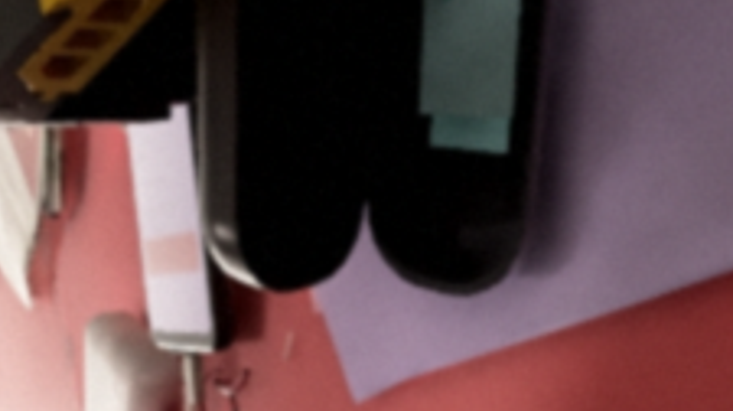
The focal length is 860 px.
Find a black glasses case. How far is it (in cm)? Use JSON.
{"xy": [281, 27], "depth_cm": 21.6}
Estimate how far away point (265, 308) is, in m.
0.336
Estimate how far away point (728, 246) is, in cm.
16.4
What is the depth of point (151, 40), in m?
0.257
